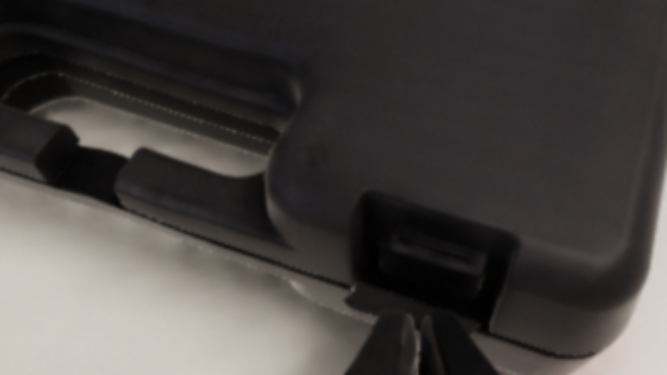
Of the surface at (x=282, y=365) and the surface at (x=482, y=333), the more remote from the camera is the surface at (x=282, y=365).
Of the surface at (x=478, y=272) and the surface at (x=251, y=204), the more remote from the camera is the surface at (x=251, y=204).
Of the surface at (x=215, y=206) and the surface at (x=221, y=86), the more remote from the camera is the surface at (x=221, y=86).
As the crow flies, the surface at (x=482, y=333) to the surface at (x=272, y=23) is 8.9 centimeters.
